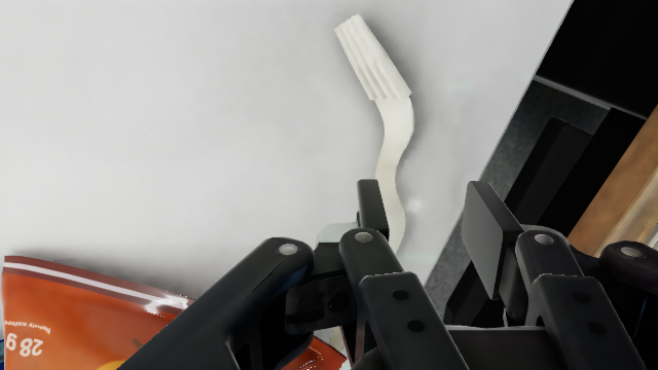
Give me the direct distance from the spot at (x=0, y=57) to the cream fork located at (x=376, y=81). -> 12.6 cm
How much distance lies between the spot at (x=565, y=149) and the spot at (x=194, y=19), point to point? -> 34.3 cm
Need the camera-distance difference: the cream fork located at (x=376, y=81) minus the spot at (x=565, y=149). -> -23.6 cm
